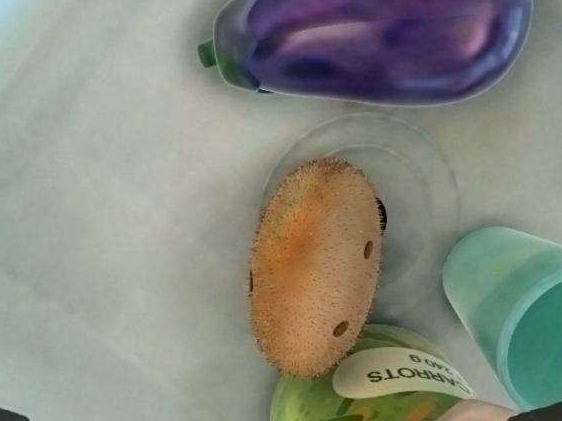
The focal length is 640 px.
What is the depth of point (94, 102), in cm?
17.2
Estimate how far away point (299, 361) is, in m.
0.151
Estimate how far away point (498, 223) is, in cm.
19.5
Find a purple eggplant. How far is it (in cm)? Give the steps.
Position in the image: (333, 27)
Endpoints: (213, 28), (529, 28)
Size in pixels = 529 - 213 = 316 px
Physical size ≈ 7.1 cm
Depth = focal length * physical size / size in pixels = 640 * 7.1 / 316 = 14.4 cm
